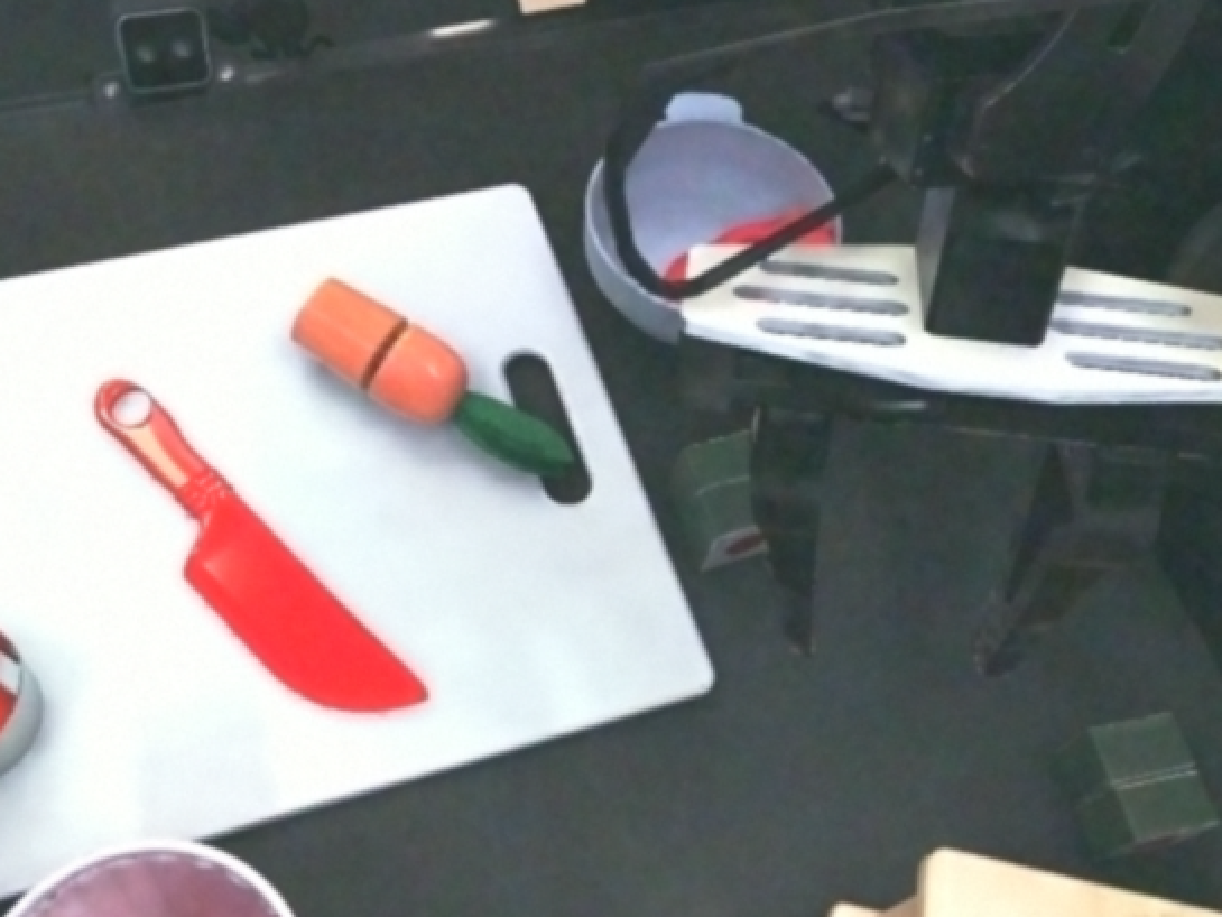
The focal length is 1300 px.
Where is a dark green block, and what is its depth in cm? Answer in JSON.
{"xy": [1173, 808], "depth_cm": 49.5}
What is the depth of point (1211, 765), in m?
0.543
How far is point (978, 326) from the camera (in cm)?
31.7
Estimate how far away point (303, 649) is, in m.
0.523
